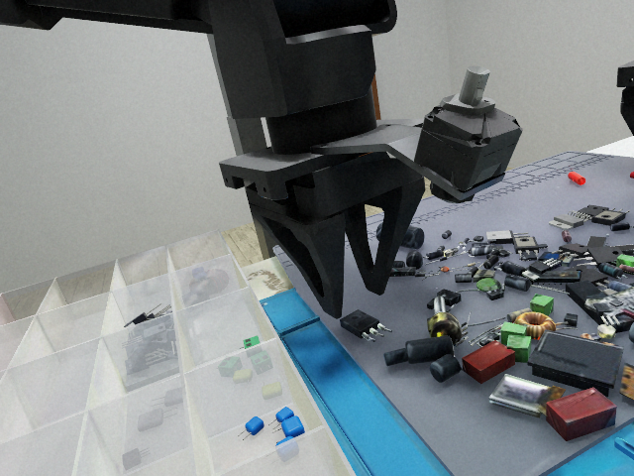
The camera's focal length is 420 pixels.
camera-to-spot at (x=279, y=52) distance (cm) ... 17.2
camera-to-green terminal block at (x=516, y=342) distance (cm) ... 21.8
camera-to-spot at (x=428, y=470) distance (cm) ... 17.6
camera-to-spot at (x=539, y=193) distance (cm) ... 43.0
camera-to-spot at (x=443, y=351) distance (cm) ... 22.3
